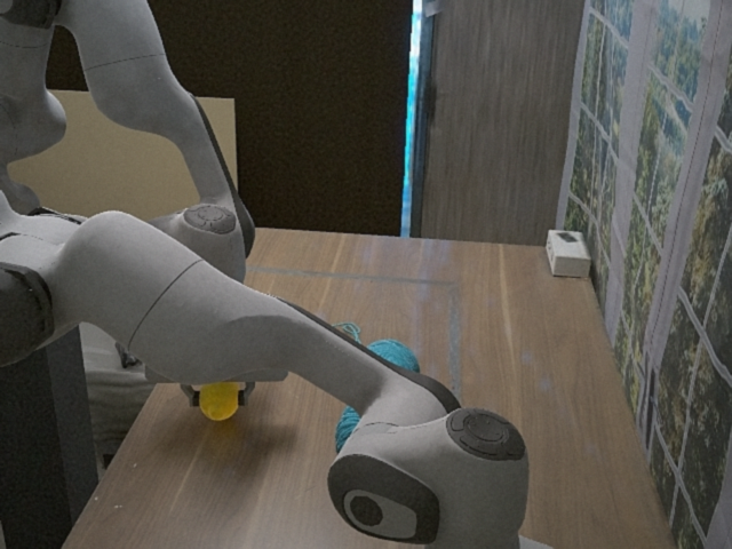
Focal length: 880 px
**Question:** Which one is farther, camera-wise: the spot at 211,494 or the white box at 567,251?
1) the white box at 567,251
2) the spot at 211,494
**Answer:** 1

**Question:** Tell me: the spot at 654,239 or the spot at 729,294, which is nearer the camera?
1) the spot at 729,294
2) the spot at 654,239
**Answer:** 1

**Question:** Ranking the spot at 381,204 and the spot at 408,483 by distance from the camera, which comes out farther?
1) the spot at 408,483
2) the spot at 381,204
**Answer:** 2

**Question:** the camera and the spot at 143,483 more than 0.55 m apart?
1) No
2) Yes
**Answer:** 2

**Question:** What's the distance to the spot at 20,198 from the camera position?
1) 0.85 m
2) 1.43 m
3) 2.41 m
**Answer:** 2

